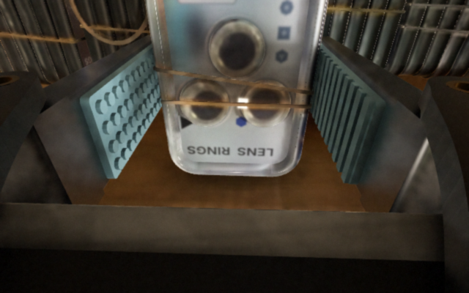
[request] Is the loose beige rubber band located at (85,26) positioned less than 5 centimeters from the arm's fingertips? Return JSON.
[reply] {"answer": false}
